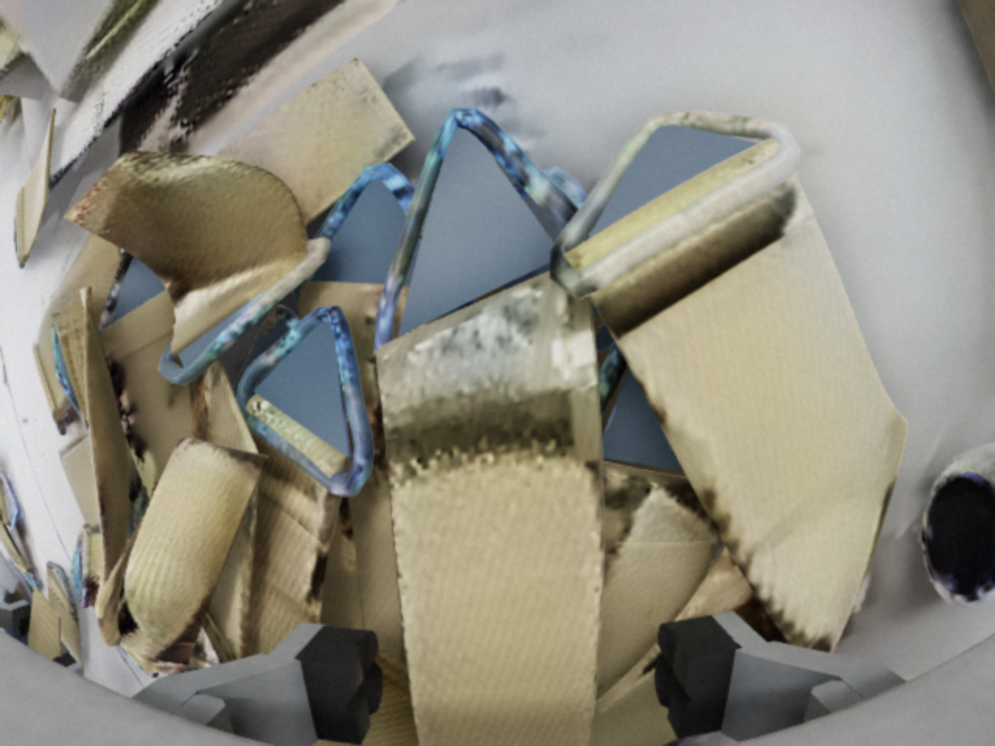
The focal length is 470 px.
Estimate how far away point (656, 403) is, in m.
0.073
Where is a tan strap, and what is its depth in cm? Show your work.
Pixel: (509, 561)
Edges: (384, 437), (601, 419)
Size in pixels = sqrt((601 - 384)^2 + (437 - 419)^2) = 218 px
Physical size: about 3.8 cm
Distance from the camera = focal length * physical size / size in pixels = 470 * 3.8 / 218 = 8.2 cm
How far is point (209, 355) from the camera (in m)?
0.092
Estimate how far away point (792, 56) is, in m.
0.077
